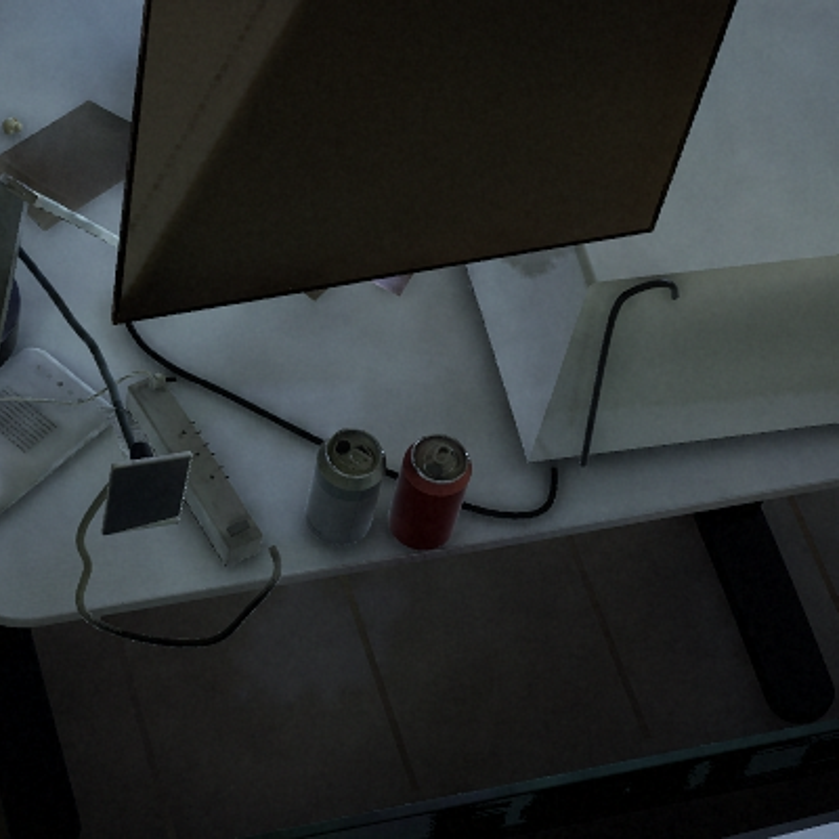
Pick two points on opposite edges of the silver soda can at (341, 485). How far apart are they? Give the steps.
Physical size: about 6.5 cm
Edges: (312, 477), (379, 495)
Apparent size = sqrt((379 - 312)^2 + (495 - 477)^2) = 69 px
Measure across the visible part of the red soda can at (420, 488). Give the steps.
Physical size: about 6.8 cm
Edges: (396, 481), (463, 503)
Apparent size = sqrt((463 - 396)^2 + (503 - 481)^2) = 71 px
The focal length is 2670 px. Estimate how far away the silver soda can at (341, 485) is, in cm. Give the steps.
Depth = focal length * physical size / apparent size = 2670 * 6.5 / 69 = 251.5 cm
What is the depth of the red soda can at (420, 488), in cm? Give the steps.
Depth = focal length * physical size / apparent size = 2670 * 6.8 / 71 = 255.7 cm
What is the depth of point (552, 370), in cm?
252.6
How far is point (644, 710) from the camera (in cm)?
337.0
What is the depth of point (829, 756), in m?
3.292
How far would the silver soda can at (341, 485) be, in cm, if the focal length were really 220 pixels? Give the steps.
Depth = focal length * physical size / apparent size = 220 * 6.5 / 69 = 20.7 cm
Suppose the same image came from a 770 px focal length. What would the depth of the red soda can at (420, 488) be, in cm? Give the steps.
Depth = focal length * physical size / apparent size = 770 * 6.8 / 71 = 73.7 cm
